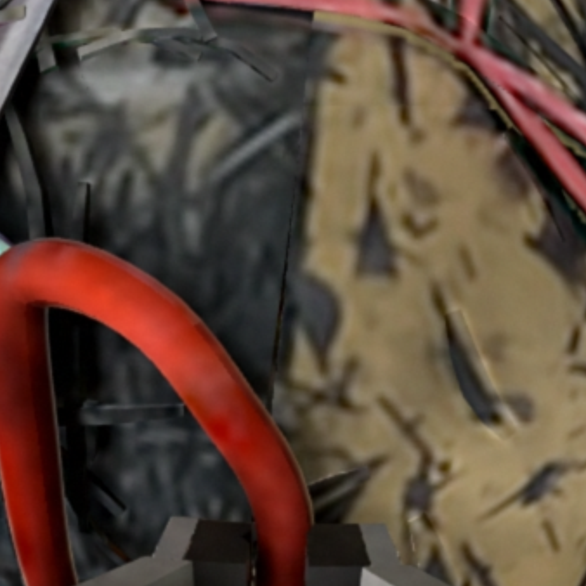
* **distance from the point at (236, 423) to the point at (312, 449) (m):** 0.03
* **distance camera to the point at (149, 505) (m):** 0.10
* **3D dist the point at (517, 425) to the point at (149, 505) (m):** 0.09
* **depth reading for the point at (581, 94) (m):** 0.10
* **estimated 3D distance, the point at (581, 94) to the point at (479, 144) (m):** 0.03
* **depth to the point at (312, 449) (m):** 0.10
